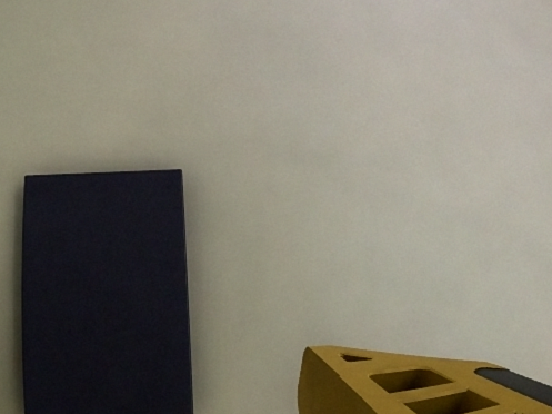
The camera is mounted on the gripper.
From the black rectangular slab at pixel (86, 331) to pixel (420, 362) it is 0.089 meters.
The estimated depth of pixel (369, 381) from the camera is 0.068 meters.
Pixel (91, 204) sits 0.131 meters from the camera.
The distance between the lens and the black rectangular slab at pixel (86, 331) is 0.123 meters.
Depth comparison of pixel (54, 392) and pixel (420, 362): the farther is pixel (54, 392).
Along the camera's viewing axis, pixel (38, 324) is 0.120 meters out.
